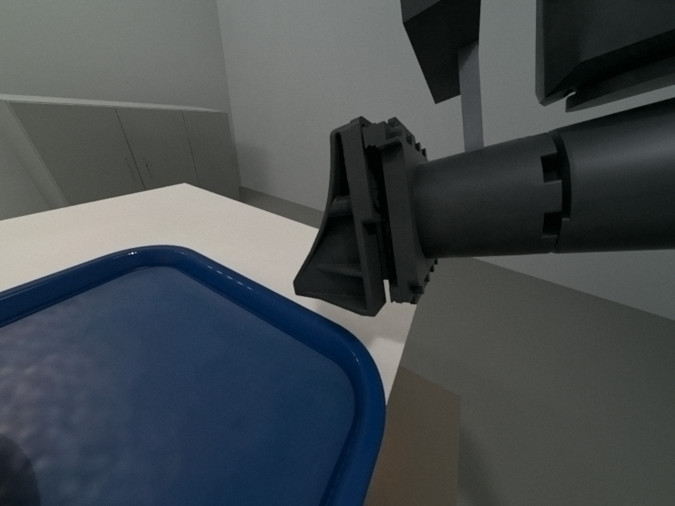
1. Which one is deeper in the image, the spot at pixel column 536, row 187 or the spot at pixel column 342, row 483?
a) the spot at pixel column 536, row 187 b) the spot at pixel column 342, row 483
b
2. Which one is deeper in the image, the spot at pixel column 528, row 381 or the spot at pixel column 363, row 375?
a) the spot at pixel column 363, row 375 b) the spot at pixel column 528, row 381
b
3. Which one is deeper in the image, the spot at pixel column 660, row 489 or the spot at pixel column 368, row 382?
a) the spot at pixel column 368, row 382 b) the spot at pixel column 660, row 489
b
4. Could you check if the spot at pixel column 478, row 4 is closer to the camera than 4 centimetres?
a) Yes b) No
b
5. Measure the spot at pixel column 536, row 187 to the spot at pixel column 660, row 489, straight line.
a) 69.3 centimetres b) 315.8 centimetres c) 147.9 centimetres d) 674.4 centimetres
c
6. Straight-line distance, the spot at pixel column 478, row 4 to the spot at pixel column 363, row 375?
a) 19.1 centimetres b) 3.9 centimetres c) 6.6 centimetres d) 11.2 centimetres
a
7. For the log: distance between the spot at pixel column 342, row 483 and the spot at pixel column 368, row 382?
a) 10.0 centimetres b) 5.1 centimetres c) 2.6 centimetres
b
